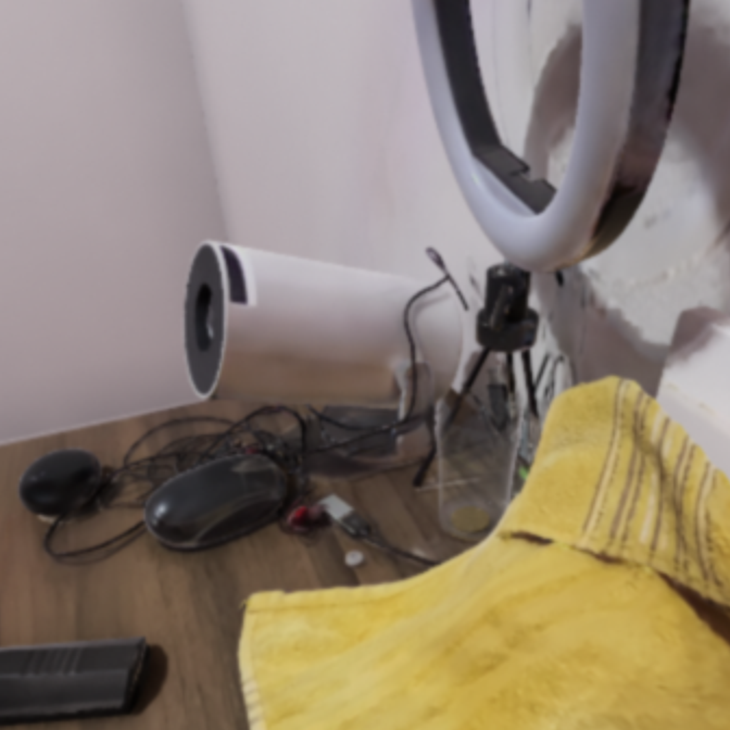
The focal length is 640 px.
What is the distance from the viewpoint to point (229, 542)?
0.425m

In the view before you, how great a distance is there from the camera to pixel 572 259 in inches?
11.42

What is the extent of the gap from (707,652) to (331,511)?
269 millimetres

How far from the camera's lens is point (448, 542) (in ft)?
1.344

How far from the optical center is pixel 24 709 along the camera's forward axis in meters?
0.302

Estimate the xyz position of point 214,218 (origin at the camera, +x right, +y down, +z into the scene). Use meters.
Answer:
(-0.378, -0.328, 1.840)

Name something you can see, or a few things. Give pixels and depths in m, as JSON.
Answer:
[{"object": "black remote", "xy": [53, 696], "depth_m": 0.304}, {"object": "clear container", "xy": [476, 424], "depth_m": 0.424}, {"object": "black wired mouse", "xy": [257, 483], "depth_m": 0.439}, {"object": "white projector", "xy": [366, 368], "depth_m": 0.446}]

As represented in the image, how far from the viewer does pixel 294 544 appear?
1.372 feet

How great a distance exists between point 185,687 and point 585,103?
32.2 cm

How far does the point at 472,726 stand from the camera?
0.236 m

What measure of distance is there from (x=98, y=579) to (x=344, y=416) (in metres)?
0.226

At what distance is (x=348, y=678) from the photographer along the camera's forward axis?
0.961 ft

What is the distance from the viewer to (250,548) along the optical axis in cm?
41.7

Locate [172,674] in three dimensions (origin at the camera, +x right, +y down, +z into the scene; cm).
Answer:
(-10.5, 17.4, 32.7)
